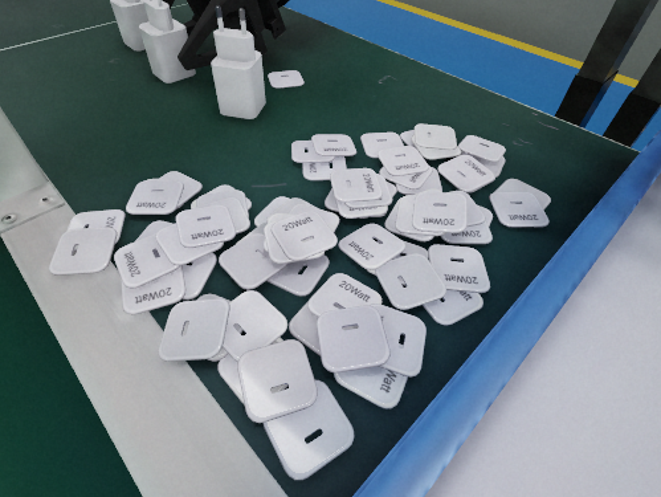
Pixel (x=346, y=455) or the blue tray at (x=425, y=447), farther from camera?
Pixel (x=346, y=455)
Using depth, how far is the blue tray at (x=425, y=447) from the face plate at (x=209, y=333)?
10 centimetres
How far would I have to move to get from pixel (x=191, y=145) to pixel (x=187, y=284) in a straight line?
13 centimetres
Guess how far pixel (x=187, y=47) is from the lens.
32 centimetres
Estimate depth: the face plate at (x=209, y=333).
18 centimetres
